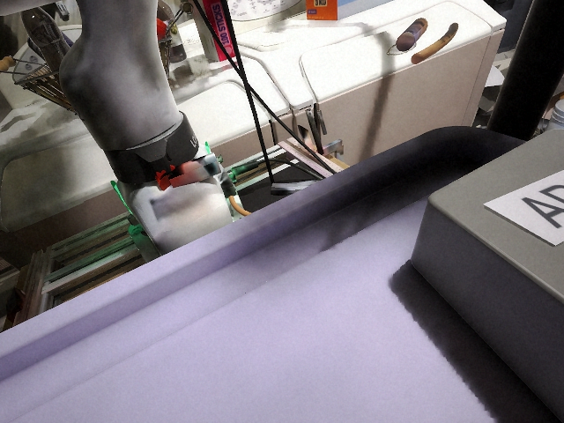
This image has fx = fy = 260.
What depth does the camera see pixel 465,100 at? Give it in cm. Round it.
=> 88 centimeters
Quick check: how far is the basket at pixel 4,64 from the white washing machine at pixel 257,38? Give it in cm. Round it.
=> 63 centimeters
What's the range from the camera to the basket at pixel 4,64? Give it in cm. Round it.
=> 54 centimeters
